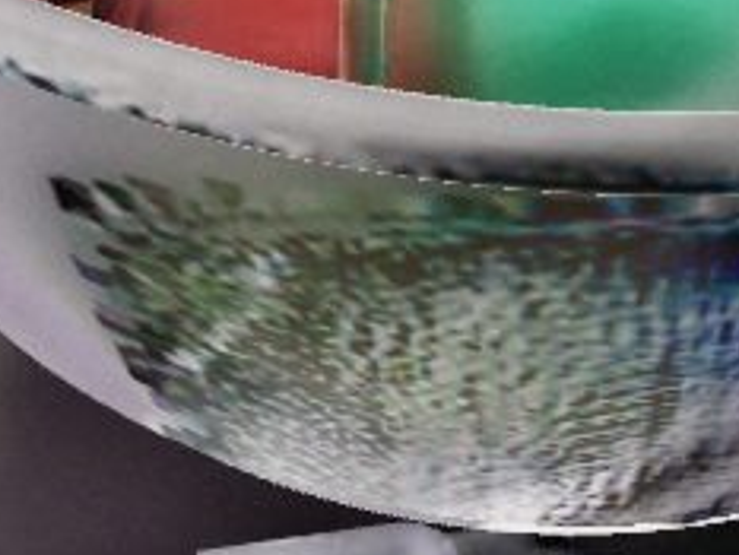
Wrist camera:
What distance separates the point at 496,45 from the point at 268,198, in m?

0.035 m

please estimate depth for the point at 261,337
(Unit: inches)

5.5 in

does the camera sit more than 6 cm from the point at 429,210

yes

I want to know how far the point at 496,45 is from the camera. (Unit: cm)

15.3 cm

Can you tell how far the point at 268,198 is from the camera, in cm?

12.3 cm

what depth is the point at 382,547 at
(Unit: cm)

18.2 cm

